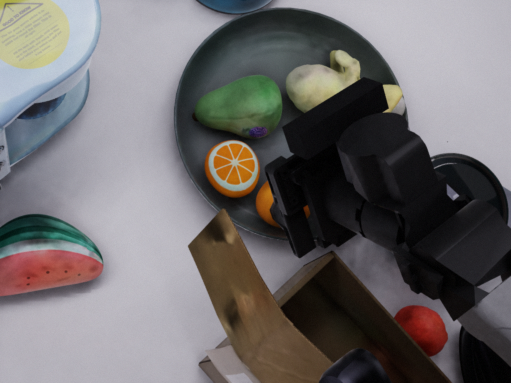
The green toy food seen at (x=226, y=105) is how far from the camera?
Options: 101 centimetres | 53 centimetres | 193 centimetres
101 centimetres
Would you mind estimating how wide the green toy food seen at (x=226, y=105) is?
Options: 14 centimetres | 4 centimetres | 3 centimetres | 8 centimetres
8 centimetres
